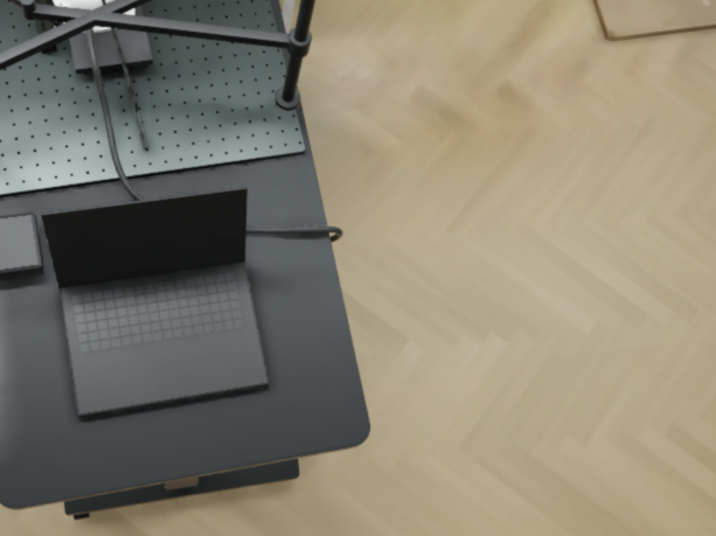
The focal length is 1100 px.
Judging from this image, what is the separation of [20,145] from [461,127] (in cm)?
141.7

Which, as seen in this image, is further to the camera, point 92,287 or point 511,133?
point 511,133

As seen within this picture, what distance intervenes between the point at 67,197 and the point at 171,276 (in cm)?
25.5

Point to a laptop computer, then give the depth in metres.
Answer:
[144,276], 2.073 metres

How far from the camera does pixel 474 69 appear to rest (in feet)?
10.66

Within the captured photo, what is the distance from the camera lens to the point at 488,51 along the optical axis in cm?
327.9

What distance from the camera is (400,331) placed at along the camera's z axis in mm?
2925

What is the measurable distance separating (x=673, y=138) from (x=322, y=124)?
41.04 inches

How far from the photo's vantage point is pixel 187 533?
8.708ft

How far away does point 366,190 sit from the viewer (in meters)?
3.06

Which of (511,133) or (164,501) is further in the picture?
(511,133)

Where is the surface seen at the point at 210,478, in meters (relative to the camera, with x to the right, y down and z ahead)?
(-0.357, 0.510, 2.645)

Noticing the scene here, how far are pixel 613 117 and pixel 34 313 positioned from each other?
6.233ft

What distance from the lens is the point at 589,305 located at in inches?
119.48

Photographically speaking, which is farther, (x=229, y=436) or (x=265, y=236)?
(x=265, y=236)

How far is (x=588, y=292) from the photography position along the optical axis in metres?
3.05

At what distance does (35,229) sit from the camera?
2048mm

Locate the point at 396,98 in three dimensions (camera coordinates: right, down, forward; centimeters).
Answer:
(11.0, -48.2, 317.6)
